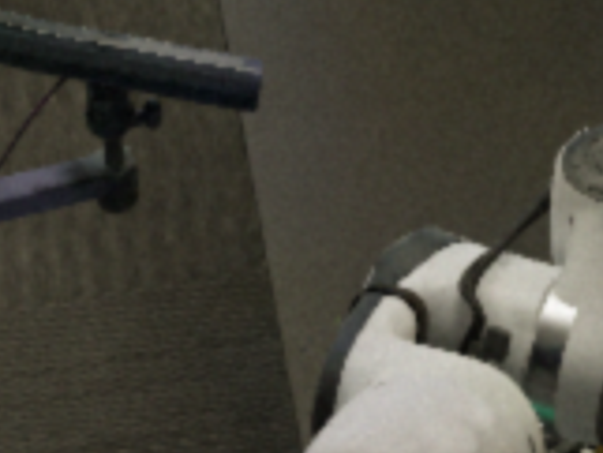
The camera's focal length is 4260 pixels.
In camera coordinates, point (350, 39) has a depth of 328 cm.
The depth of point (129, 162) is 257 cm.
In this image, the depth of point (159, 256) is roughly 409 cm.
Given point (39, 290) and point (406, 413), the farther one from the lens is point (39, 290).
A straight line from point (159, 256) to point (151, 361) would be 13 cm long.
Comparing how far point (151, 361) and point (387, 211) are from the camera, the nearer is point (387, 211).
